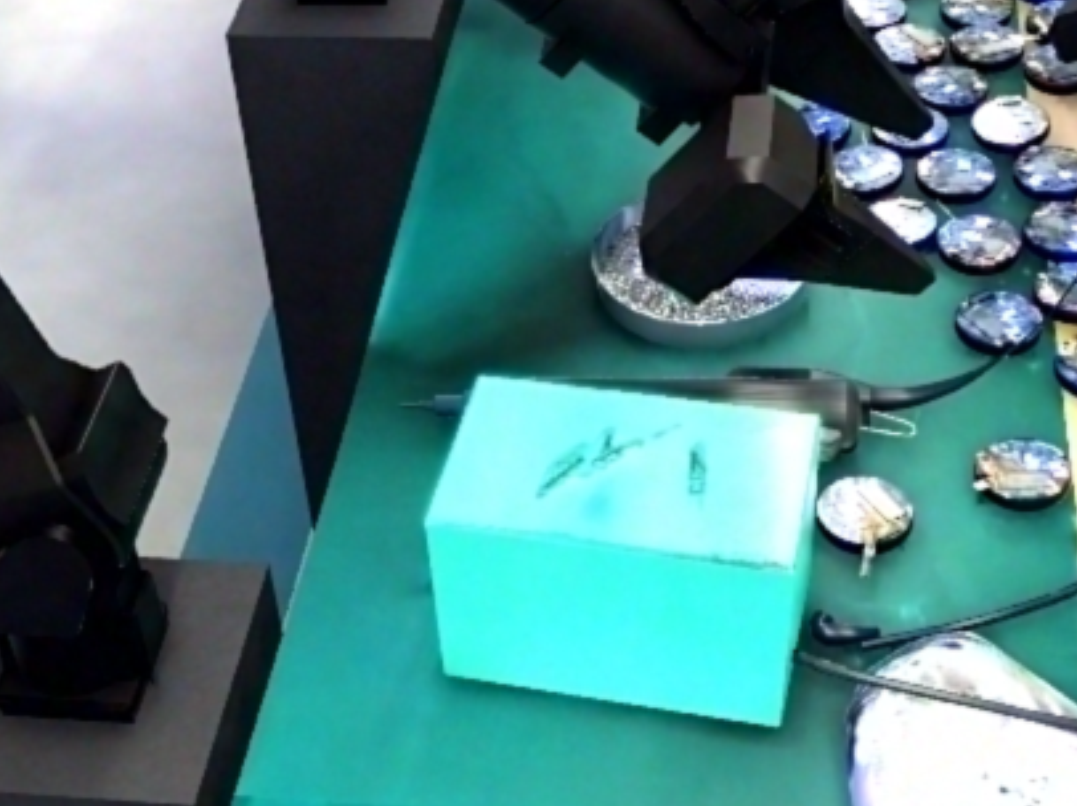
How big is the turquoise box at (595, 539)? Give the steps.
Real span ≈ 15.9 cm
Edges: (430, 513), (808, 573)
Span in pixels = √((808 − 430)² + (573 − 513)²) = 383 px
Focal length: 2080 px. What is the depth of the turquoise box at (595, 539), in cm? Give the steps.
Distance from the camera = focal length × real span / span in pixels = 2080 × 15.9 / 383 = 86.3 cm
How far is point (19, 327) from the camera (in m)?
0.840
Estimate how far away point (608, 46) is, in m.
0.678
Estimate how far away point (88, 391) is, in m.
0.862
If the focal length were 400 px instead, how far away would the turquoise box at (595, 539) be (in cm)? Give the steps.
Distance from the camera = focal length × real span / span in pixels = 400 × 15.9 / 383 = 16.6 cm
